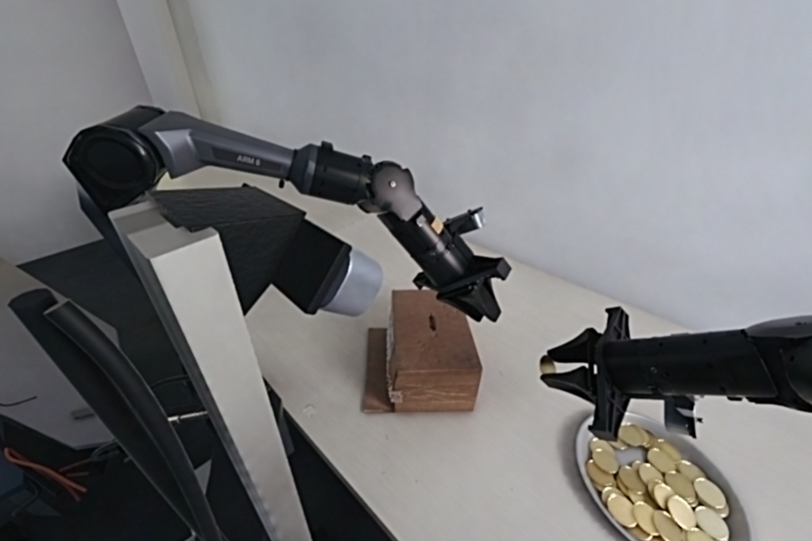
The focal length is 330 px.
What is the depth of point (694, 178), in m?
0.608
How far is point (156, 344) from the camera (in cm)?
161.7
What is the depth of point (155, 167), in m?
0.294
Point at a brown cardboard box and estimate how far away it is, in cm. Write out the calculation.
Position in the image: (423, 327)
Edge pixels: (423, 289), (423, 412)
Span in the image = 412 − 289 = 123 px
Actual span ≈ 22.0 cm
Distance from the camera = focal length × actual span ÷ span in the image = 330 × 22.0 ÷ 123 = 59.0 cm
